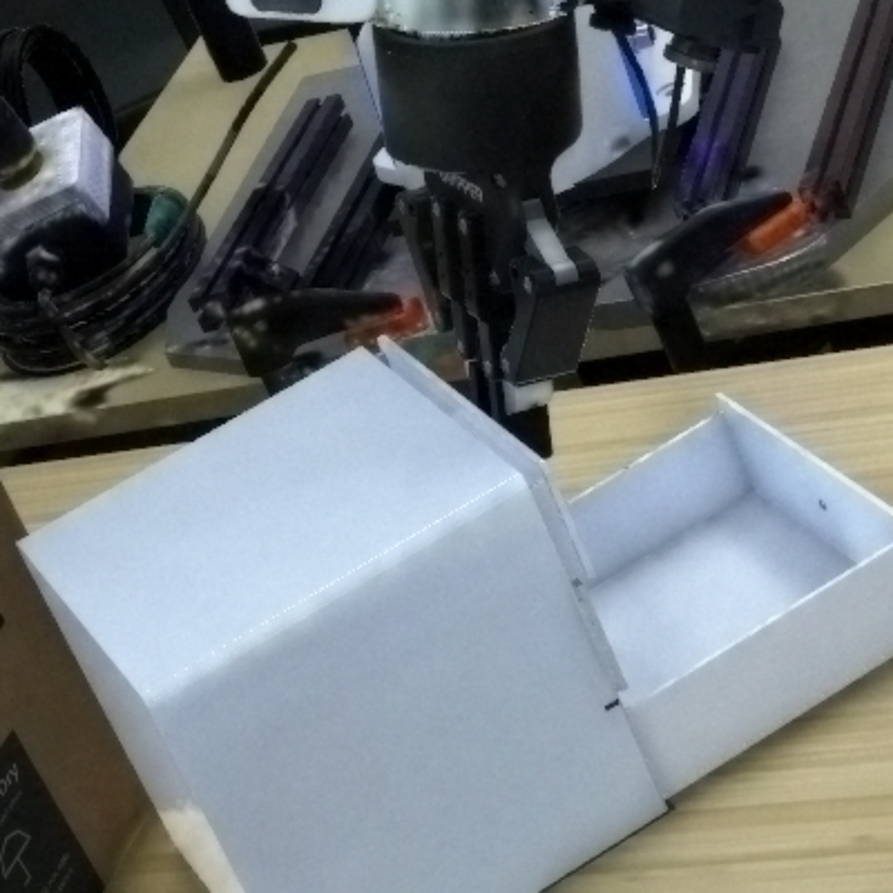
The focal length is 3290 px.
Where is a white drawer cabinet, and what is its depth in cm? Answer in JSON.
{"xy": [244, 653], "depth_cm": 116.3}
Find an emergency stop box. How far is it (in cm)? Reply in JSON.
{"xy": [36, 190], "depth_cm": 181.5}
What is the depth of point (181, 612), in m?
1.193
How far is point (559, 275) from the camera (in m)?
1.196
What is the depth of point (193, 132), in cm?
204.1
